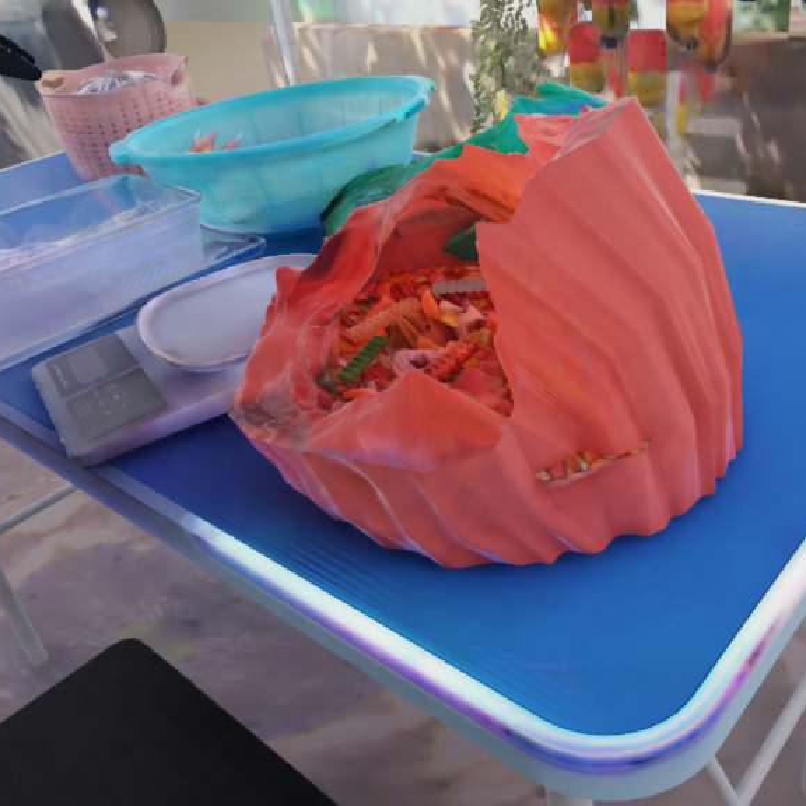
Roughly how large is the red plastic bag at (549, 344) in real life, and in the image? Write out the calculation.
Physical size ~ 24.5 cm
Edge pixels: (302, 492), (717, 244)
Size in pixels = sqrt((717 - 302)**2 + (492 - 244)**2) = 483 px
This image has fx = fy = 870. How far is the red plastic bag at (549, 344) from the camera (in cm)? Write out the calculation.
Depth = focal length * physical size / size in pixels = 870 * 24.5 / 483 = 44.1 cm
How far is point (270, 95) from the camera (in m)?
1.01
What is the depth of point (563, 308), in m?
0.39
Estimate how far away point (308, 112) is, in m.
1.02
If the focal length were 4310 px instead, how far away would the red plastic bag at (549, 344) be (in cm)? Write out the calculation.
Depth = focal length * physical size / size in pixels = 4310 * 24.5 / 483 = 218.6 cm
